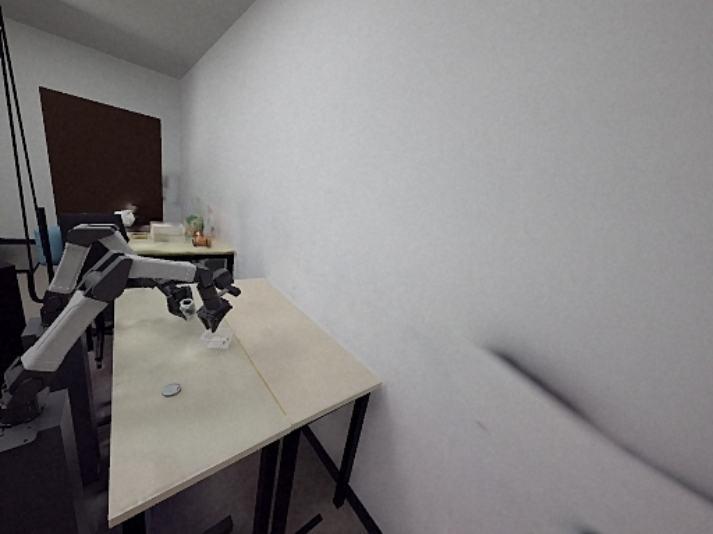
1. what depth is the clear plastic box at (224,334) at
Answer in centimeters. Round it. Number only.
116
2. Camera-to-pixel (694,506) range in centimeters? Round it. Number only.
50
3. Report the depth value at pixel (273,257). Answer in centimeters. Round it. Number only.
184
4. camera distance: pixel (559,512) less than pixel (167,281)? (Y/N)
Y
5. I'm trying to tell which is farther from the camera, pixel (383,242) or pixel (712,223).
pixel (383,242)
